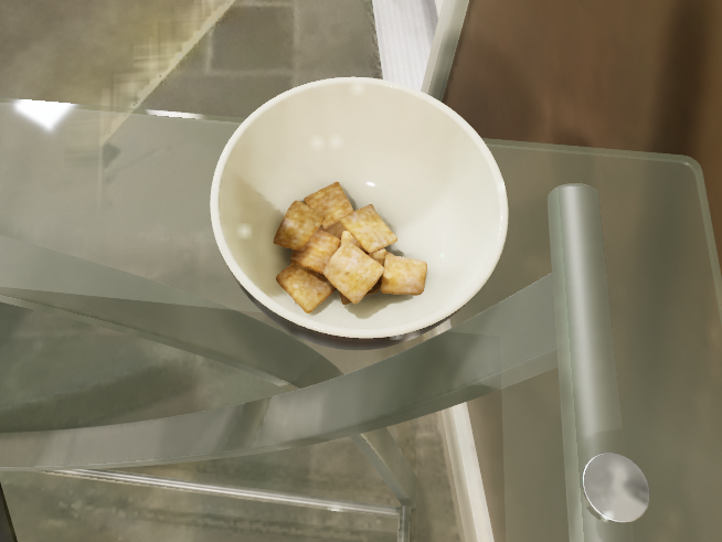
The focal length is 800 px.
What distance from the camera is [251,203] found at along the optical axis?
1.124 ft

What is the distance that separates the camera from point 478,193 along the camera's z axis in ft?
1.078

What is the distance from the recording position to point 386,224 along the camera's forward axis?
1.195ft

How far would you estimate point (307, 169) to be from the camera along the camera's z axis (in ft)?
1.179

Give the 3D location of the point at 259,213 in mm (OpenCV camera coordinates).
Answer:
(-45, -26, 348)

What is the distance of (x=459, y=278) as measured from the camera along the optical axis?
0.331 m

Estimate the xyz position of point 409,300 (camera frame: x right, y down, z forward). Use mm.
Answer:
(20, 11, 346)

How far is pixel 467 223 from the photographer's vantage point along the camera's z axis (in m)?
0.339

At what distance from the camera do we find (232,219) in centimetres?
32.4

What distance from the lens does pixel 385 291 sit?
0.345 metres

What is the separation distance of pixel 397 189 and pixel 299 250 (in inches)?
2.12

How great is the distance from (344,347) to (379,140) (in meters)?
0.102

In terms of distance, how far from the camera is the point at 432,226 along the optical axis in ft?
1.171

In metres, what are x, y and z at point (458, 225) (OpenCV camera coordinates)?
(0.041, -0.020, 0.345)
